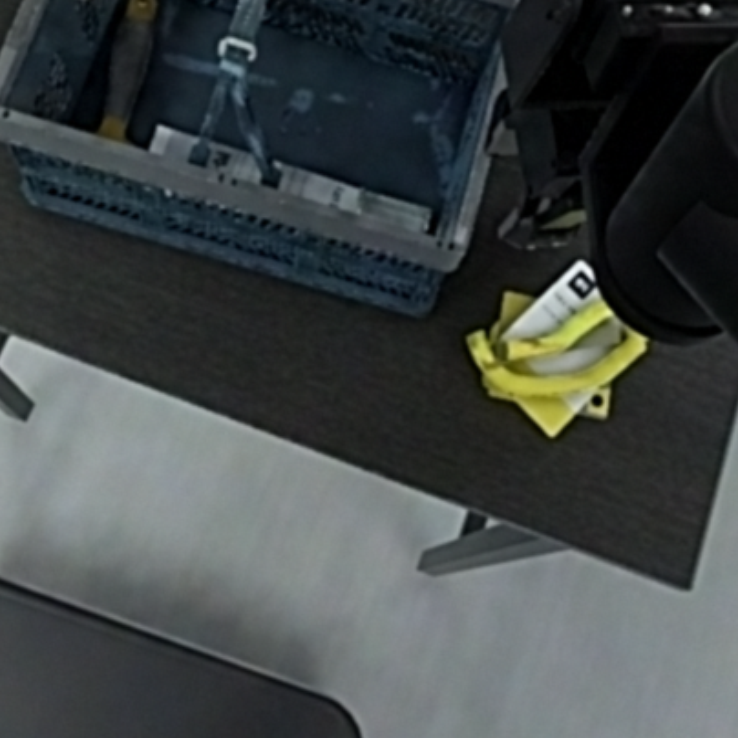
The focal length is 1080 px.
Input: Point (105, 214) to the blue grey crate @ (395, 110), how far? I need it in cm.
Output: 23.0 centimetres
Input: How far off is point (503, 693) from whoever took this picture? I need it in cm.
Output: 158.0 centimetres
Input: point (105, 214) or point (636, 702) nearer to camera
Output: point (105, 214)
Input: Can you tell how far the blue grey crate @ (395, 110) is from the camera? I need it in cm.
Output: 81.7 centimetres
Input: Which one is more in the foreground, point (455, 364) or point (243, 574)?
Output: point (455, 364)
